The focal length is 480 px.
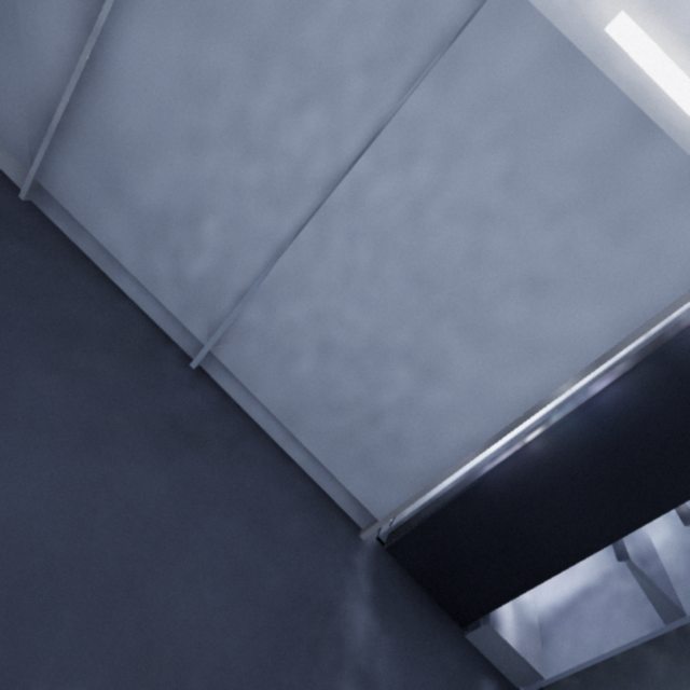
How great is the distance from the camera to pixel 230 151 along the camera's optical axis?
199.5 centimetres

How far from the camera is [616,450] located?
1.840m

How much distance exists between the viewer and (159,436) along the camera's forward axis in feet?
6.450

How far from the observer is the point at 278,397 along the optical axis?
7.494ft

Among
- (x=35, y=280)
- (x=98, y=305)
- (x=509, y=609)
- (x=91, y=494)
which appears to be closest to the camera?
(x=91, y=494)

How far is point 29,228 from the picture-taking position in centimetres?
228.9

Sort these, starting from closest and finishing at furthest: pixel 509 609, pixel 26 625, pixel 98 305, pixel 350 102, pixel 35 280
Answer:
pixel 26 625 < pixel 350 102 < pixel 35 280 < pixel 98 305 < pixel 509 609

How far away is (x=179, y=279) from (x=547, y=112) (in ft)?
5.452

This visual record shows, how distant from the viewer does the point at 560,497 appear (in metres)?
1.957

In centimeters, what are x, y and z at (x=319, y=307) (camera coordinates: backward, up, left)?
(-208.9, 16.1, 11.0)

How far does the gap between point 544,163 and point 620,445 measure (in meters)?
1.086

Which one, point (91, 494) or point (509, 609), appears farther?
point (509, 609)

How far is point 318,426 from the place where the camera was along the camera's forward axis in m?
2.262

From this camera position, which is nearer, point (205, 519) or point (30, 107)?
point (205, 519)

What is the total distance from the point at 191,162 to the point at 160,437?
3.826ft

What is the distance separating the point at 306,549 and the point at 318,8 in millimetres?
2133

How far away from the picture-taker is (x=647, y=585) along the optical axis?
203.1 centimetres

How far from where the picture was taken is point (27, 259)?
7.033 feet

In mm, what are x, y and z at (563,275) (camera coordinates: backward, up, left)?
(-1754, 253, -795)

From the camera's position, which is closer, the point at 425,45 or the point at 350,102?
the point at 425,45

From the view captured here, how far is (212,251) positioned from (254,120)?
1.912 feet

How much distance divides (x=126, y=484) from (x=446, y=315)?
1.356m

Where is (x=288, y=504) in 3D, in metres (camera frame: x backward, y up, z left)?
(-2.193, -0.725, 0.258)
